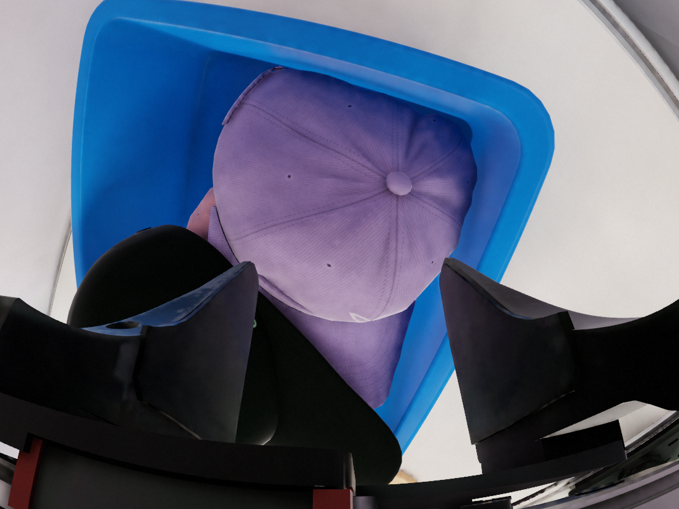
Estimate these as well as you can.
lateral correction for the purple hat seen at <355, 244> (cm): right 0.2
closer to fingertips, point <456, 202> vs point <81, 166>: point <456, 202>
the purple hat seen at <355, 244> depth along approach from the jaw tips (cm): 2.6
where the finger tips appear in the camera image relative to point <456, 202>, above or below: below
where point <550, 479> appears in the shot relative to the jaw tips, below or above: below
